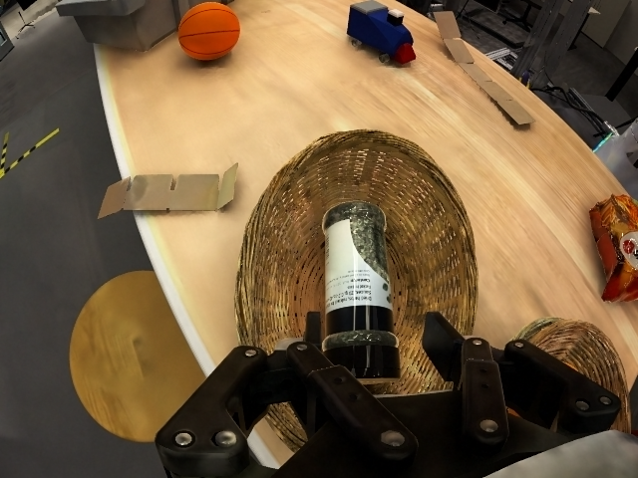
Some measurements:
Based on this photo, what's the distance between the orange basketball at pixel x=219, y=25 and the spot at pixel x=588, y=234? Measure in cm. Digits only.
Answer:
52.9
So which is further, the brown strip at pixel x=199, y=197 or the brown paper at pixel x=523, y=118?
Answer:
brown paper
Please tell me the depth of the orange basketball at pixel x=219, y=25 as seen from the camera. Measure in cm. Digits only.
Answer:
33.0
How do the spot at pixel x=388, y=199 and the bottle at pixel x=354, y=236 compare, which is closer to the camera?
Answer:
bottle at pixel x=354, y=236
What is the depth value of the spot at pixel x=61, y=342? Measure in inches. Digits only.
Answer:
43.2
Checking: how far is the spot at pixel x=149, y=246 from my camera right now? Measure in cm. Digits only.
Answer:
26.1
